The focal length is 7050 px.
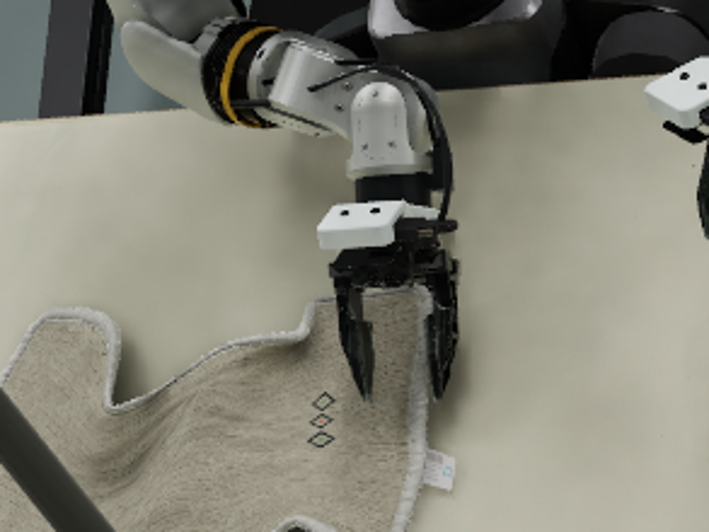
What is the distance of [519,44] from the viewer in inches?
183.00

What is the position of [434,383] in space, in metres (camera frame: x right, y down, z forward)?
(0.050, 0.074, 4.419)

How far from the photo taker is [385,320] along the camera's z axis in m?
4.499

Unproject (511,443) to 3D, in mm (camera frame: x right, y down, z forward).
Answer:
(98, 111, 4410)

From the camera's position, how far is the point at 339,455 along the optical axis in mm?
4450

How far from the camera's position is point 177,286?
459.1cm

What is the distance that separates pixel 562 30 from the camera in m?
4.672

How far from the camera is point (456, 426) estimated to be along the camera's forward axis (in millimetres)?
4435

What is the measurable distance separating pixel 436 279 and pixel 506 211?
11.5 centimetres

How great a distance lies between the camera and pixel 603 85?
4.547 m

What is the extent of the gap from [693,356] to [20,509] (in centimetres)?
45.7

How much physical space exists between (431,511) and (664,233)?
0.235m

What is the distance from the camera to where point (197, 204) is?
4.624 metres

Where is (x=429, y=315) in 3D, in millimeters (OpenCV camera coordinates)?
(47, 31, 4416)

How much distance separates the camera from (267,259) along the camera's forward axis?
457.4cm
